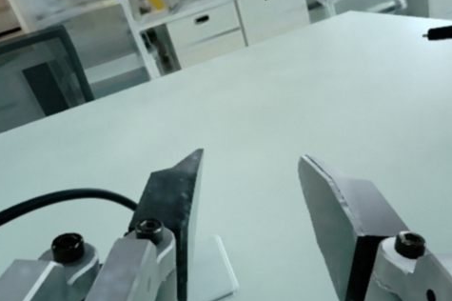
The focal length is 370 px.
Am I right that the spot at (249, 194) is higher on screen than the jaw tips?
no
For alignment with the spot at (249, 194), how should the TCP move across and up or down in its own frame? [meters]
right 0.010 meters; down 0.098 meters
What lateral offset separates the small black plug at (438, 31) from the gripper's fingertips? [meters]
right 0.143 meters
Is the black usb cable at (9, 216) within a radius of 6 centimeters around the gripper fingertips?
no
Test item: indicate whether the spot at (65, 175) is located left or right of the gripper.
left
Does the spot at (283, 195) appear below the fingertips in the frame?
yes
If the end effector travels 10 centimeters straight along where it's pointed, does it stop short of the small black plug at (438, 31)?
yes
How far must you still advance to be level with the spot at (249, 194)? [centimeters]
15.3 centimeters
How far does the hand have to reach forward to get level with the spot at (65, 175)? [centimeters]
29.6 centimeters
